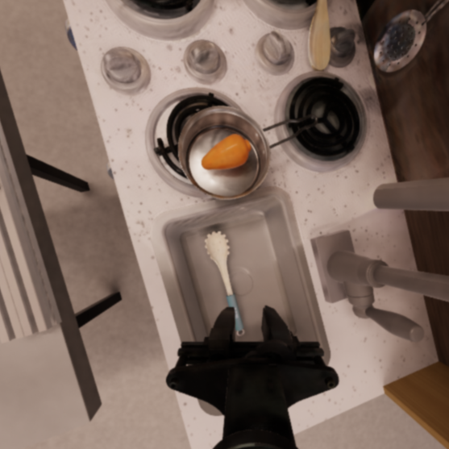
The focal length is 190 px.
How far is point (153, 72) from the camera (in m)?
0.23
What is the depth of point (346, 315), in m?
0.27
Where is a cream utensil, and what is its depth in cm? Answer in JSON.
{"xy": [214, 241], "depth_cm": 30.6}
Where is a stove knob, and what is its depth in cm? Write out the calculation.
Location: (278, 42)
Edge pixels: (267, 59), (286, 37)
Apparent size = √((286 − 267)² + (59 − 37)²) = 29 px
Real size ≈ 3.8 cm
Depth = focal length × real size ÷ apparent size = 190 × 3.8 ÷ 29 = 24.9 cm
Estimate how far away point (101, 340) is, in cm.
76.9
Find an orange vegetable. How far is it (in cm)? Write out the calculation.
Location: (239, 147)
Edge pixels: (206, 169), (249, 141)
Apparent size = √((249 − 206)² + (169 − 141)²) = 51 px
Real size ≈ 5.4 cm
Depth = focal length × real size ÷ apparent size = 190 × 5.4 ÷ 51 = 20.1 cm
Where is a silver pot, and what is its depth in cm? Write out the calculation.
Location: (215, 183)
Edge pixels: (242, 196), (249, 115)
Apparent size = √((249 − 242)² + (196 − 115)²) = 81 px
Real size ≈ 8.7 cm
Depth = focal length × real size ÷ apparent size = 190 × 8.7 ÷ 81 = 20.4 cm
